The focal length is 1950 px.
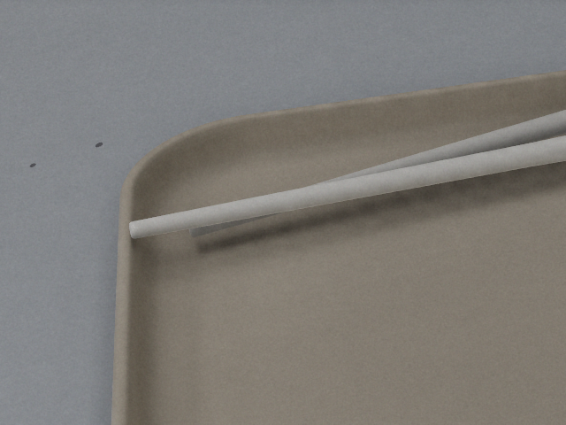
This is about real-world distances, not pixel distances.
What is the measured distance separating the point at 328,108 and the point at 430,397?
5.13 inches

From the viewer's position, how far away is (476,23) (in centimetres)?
63.5

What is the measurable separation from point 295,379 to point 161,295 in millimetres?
55

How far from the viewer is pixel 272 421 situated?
465mm

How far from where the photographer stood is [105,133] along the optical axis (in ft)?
1.986

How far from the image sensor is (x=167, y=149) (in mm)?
562

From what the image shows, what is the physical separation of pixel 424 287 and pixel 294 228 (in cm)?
4.9

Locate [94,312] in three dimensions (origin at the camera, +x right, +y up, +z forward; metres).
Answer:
(-0.050, -0.027, 0.522)

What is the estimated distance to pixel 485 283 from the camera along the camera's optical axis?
503mm

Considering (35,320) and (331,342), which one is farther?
(35,320)

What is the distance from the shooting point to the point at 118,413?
1.489 ft

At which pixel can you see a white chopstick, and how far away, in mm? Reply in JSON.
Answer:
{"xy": [416, 175], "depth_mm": 527}

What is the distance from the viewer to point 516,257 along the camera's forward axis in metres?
0.511

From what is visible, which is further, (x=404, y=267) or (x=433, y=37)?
(x=433, y=37)

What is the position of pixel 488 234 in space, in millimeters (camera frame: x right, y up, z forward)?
(55, -6, 523)

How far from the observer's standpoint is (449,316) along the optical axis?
49.2 cm

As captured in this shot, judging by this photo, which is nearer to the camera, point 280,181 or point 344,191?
point 344,191
